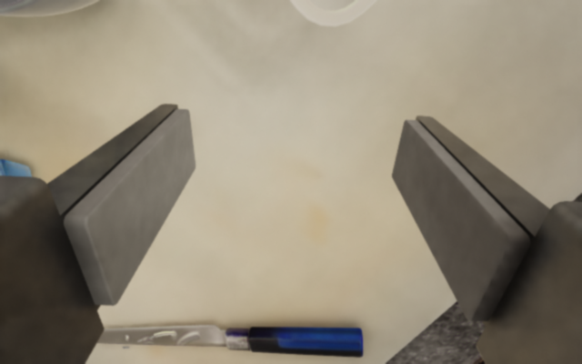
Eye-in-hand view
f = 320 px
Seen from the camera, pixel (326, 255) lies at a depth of 27.7cm.
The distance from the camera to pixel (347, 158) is 24.6cm.
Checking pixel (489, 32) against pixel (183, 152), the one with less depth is pixel (183, 152).
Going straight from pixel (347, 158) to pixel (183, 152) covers 18.0cm.
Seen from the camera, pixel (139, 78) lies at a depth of 24.0cm.
